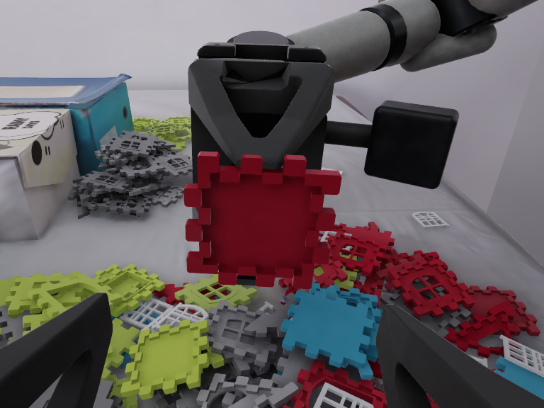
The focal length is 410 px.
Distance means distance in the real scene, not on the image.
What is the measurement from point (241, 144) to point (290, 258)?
4.7 cm

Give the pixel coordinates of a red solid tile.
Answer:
(288,205)

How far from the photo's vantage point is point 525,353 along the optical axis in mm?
291

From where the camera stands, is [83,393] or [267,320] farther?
[267,320]

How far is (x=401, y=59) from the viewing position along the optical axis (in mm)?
450

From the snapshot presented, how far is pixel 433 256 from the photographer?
0.392 metres

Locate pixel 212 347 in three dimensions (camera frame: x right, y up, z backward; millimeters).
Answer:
(-38, -92, -259)

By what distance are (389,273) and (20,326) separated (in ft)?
0.949

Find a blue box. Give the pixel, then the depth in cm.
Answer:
(100, 108), 55.1 cm

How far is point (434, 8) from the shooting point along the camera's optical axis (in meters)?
0.453

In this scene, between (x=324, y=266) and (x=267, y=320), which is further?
(x=324, y=266)

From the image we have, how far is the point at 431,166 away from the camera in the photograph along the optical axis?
0.229 m

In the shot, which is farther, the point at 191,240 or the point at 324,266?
the point at 324,266

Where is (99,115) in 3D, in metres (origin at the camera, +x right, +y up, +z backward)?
(-0.239, 0.124, -0.546)

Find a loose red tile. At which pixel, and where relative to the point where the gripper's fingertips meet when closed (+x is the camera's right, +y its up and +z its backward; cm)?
[463,336], offset (15.0, -6.8, -20.4)

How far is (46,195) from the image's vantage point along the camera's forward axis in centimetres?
42.7

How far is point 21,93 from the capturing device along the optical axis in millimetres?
558

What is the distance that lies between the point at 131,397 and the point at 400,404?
0.206 metres

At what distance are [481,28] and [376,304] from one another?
347mm

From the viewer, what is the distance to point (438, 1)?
1.505ft

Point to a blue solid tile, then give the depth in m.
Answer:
(346, 335), 0.255 m
